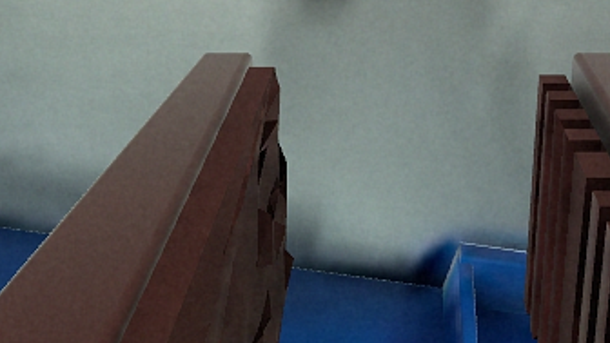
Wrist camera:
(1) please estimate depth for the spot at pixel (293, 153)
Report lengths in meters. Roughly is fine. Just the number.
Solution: 0.15
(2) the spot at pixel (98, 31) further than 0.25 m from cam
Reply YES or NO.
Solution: NO
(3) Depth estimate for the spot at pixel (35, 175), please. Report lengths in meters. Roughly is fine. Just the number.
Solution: 0.15
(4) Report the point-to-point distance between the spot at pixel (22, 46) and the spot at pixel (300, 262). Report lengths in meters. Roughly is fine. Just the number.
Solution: 0.06
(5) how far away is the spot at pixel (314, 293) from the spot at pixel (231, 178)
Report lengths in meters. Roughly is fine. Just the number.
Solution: 0.11
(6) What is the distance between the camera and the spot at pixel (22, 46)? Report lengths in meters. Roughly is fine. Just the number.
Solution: 0.14
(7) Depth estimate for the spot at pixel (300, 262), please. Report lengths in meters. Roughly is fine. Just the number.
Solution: 0.16
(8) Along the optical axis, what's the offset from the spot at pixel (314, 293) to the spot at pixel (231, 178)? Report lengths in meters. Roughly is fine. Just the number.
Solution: -0.10
